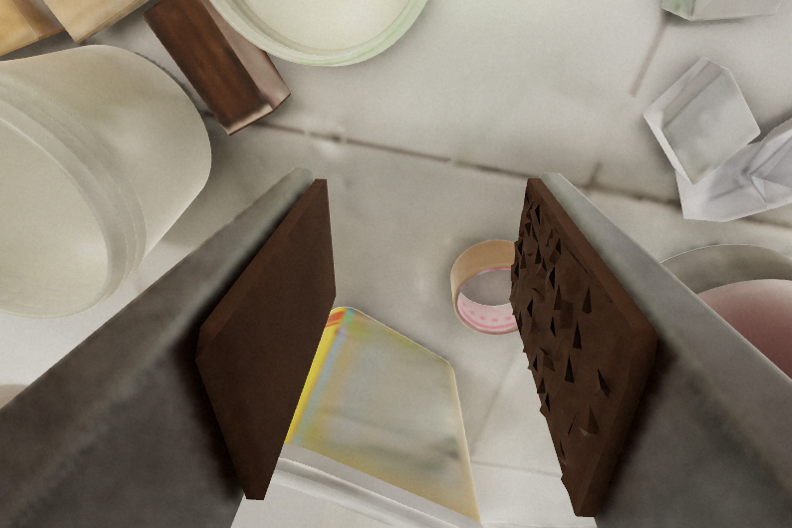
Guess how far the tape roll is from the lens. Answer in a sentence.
The image puts the tape roll at a depth of 165 mm.

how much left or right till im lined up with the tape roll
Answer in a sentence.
The lateral shift required before the jaws line up with the tape roll is 22 mm to the right.

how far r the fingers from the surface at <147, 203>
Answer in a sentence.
Measured from the fingertips, the surface at <147, 203> is 69 mm away.

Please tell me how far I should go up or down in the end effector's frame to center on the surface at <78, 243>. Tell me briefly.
Move the gripper 20 mm down.

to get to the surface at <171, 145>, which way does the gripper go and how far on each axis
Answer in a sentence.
The displacement from the fingertips to the surface at <171, 145> in the end-effector frame is 67 mm to the left, 9 mm up and 39 mm forward.

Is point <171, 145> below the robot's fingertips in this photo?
No.

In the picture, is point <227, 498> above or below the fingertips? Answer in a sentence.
Point <227, 498> appears below the fingertips in the picture.

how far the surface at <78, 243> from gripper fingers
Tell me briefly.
The surface at <78, 243> sits 111 mm from the gripper's fingertips.

